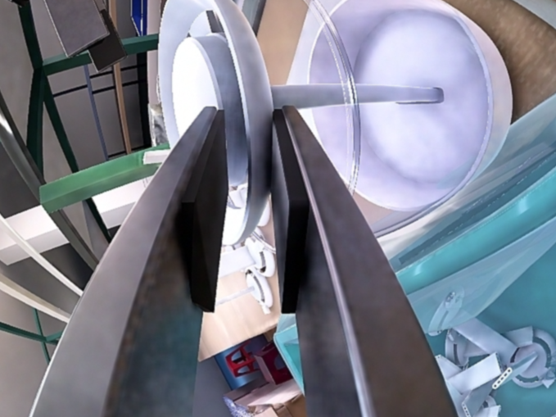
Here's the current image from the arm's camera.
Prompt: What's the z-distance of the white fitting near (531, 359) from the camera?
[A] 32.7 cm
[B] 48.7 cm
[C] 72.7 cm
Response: A

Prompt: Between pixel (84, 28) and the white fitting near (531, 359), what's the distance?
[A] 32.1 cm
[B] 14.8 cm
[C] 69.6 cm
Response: C

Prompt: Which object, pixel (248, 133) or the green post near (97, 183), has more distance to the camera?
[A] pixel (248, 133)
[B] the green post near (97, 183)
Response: B

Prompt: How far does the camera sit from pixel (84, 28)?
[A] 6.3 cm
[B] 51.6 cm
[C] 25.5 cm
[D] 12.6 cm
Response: D

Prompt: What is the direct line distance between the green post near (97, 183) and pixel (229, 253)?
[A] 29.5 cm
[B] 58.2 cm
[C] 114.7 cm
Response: A

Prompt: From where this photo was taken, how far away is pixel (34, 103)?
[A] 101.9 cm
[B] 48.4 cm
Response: B

